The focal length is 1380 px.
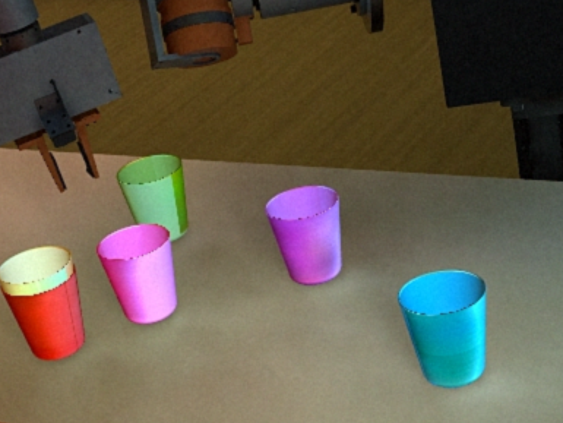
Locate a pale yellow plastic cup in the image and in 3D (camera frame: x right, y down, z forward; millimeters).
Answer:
(56, 267), at (-227, 56, 1383)

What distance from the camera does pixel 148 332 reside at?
1.38 meters

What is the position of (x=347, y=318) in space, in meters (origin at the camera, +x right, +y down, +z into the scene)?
(0.064, 0.104, 1.335)

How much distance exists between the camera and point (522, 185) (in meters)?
1.52

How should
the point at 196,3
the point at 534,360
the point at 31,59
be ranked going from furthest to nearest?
the point at 196,3
the point at 31,59
the point at 534,360

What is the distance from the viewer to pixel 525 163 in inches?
77.75

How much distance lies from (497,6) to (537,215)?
0.29 metres

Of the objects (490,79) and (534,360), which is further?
(490,79)

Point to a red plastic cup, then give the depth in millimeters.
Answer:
(53, 322), 1339 millimeters

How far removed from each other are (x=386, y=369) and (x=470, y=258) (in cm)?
20.4

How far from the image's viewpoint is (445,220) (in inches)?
58.21

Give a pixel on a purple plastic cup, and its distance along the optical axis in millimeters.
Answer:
(294, 227), 1362 millimeters

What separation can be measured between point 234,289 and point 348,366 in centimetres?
21.4

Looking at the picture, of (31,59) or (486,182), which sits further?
(486,182)

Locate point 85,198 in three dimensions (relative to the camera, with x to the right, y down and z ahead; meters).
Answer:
(-0.245, -0.016, 1.716)

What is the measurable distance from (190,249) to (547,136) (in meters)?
0.68

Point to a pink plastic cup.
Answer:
(126,249)

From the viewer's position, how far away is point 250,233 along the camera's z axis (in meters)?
1.54

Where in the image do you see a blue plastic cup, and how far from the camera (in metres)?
(451,299), 1.219 metres

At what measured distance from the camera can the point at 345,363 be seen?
126.3cm

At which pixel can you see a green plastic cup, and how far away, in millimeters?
[145,201], 1521 millimeters

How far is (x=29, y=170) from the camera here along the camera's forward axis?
183.4cm

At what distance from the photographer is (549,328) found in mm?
1251
